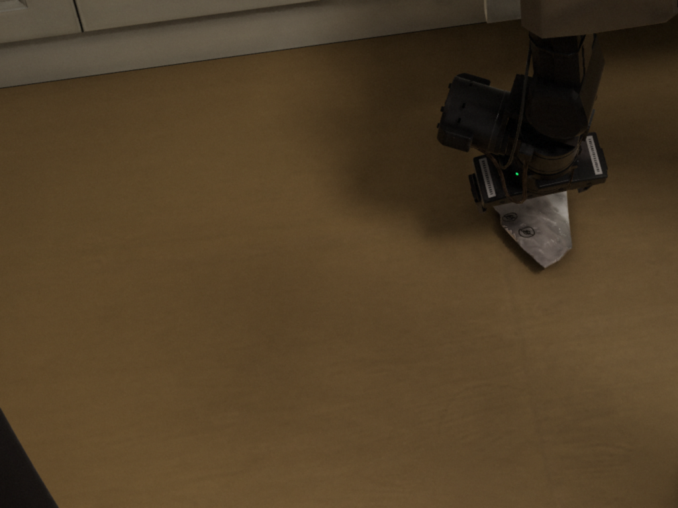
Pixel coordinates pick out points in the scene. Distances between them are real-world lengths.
A straight line from the spot at pixel [652, 353] to the spot at pixel [168, 415] would be 0.47 m long.
The spot at pixel [371, 186] has a depth from the camera of 2.07 m.
The camera sees the spot at pixel [168, 415] at a depth of 1.93 m.
The distance from the camera to the spot at pixel [652, 353] is 1.92 m.
The spot at pixel [100, 507] appears at a camera distance of 1.87 m.
The estimated depth of the spot at pixel [139, 502] from the camera is 1.87 m.
The spot at pixel [247, 301] sits 2.00 m from the camera.
